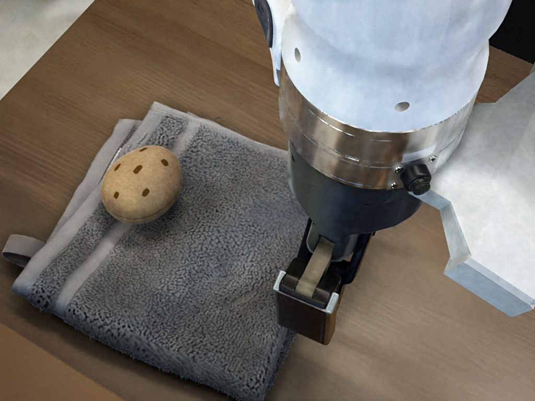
depth at the tan spotted toy:
57.9 cm.
grip width for the tan spotted toy:
5.5 cm.
